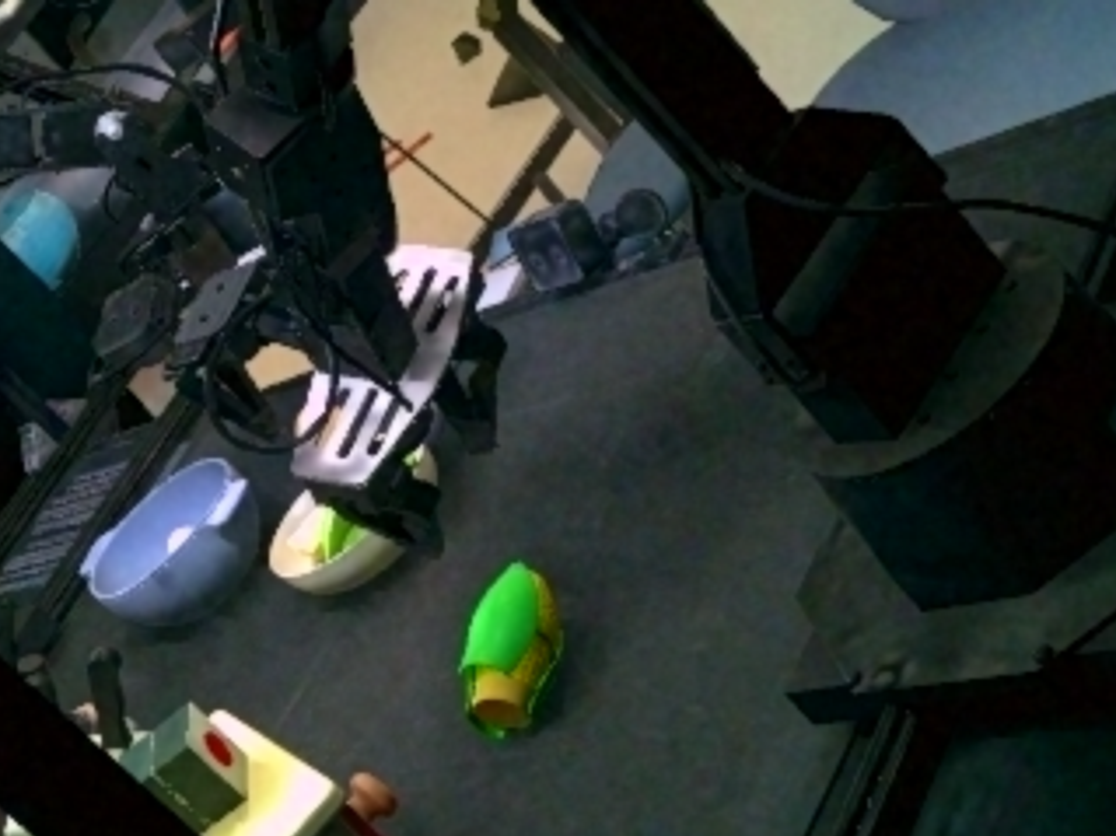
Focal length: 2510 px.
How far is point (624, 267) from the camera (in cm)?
150.3
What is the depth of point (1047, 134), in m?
1.247
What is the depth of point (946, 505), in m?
0.925
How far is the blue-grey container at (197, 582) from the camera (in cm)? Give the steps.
Actual span ~ 11.4 cm
Edge pixels: (114, 612), (250, 489)
Span in the image = sqrt((250 - 114)**2 + (612 - 489)**2) = 183 px
Distance from the camera = focal length * actual span / span in the image = 2510 * 11.4 / 183 = 156.4 cm
